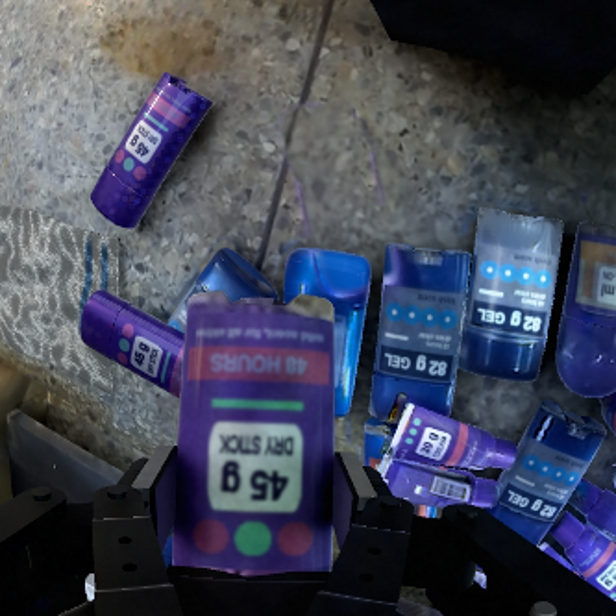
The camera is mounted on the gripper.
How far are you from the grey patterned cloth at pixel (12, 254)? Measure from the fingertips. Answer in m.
0.44 m
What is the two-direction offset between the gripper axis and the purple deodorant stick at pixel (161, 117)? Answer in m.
left by 0.08 m, up by 0.19 m
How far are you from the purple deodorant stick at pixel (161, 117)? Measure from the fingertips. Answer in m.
0.29 m
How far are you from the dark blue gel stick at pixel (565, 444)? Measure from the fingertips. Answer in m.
0.25 m
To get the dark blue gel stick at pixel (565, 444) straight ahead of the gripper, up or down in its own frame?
down
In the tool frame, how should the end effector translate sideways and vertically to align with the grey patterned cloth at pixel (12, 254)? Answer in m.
left by 0.28 m, up by 0.10 m
